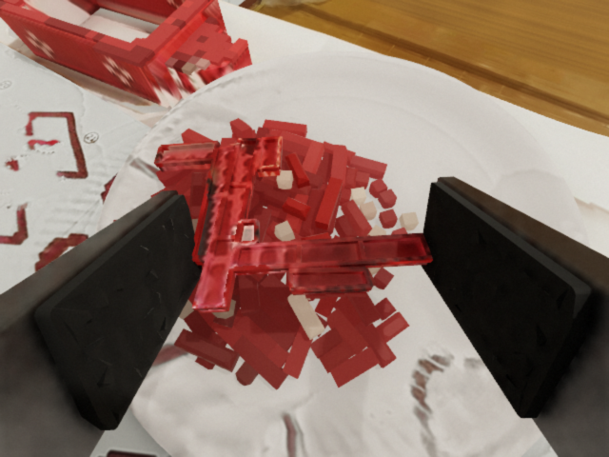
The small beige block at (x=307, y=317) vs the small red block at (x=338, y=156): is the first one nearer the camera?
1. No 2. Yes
2. Yes
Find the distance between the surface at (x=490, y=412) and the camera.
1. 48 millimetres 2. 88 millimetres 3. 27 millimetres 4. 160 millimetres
2. 88 millimetres
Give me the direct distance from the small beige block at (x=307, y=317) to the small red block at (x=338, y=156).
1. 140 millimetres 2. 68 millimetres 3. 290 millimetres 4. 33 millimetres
2. 68 millimetres
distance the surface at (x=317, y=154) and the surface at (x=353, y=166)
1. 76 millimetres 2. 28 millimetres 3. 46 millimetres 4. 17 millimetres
4. 17 millimetres
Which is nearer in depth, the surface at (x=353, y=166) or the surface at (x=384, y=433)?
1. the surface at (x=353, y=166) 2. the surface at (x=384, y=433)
2. the surface at (x=384, y=433)
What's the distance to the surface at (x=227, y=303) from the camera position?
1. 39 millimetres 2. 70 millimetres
2. 70 millimetres
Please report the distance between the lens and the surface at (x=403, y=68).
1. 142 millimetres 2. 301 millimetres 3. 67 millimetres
1. 142 millimetres
